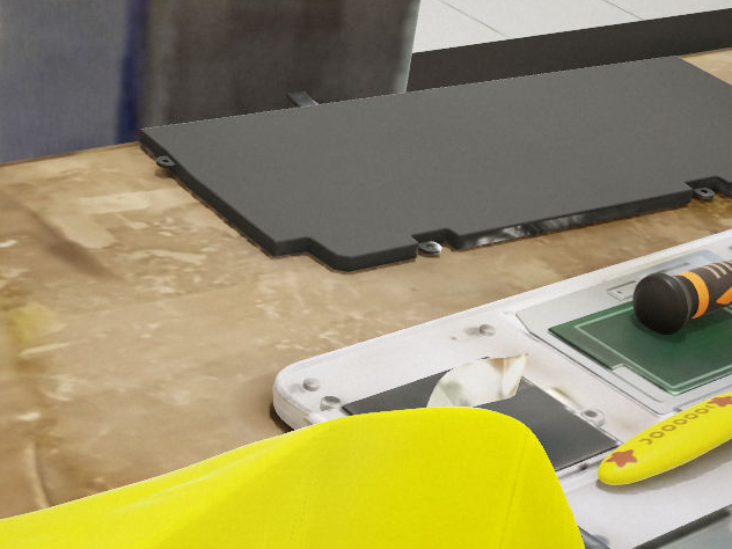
The photo places the black laptop battery near column 392, row 196 at a depth of 27.5 inches.
The photo places the point at column 2, row 125 at a depth of 37.4 inches.
The photo places the point at column 334, row 104 at a depth of 30.2 inches.
The photo places the point at column 658, row 462 at a depth of 21.5 inches.
The photo places the point at column 187, row 11 at a depth of 32.5 inches.
The photo places the point at column 330, row 24 at a depth of 34.3 inches.
